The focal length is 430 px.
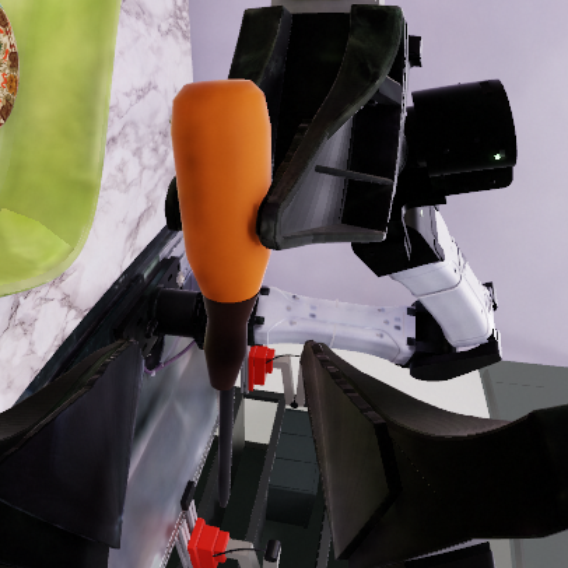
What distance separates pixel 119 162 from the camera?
1.501 feet

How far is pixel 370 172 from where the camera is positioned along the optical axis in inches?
6.95

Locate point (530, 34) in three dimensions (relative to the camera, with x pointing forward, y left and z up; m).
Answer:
(0.561, -0.425, 0.418)

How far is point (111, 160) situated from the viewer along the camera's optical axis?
0.437 metres

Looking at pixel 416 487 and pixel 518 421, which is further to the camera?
pixel 416 487

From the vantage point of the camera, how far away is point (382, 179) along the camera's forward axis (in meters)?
0.168

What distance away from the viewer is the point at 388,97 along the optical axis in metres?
0.158

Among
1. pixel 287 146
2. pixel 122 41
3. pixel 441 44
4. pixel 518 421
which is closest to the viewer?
pixel 518 421

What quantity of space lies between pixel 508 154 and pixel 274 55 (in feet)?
0.494

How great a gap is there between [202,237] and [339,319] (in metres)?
0.399

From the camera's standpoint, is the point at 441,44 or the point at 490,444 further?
the point at 441,44

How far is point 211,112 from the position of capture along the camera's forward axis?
10.0cm

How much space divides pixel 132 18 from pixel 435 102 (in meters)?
0.393

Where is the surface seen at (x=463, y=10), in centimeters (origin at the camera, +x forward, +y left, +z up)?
(56.5, -30.5, 44.2)

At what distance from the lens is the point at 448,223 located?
0.764m

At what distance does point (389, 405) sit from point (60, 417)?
0.228ft

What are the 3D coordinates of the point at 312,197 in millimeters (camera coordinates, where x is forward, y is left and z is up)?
(143, -10, 29)

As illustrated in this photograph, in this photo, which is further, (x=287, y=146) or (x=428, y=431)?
(x=287, y=146)

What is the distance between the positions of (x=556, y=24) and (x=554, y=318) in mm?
589

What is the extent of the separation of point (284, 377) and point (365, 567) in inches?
59.89

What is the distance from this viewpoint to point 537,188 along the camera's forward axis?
69.6 centimetres

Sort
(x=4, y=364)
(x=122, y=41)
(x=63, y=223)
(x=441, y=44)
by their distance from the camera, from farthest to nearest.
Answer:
1. (x=441, y=44)
2. (x=122, y=41)
3. (x=4, y=364)
4. (x=63, y=223)

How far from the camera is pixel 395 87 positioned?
0.160m
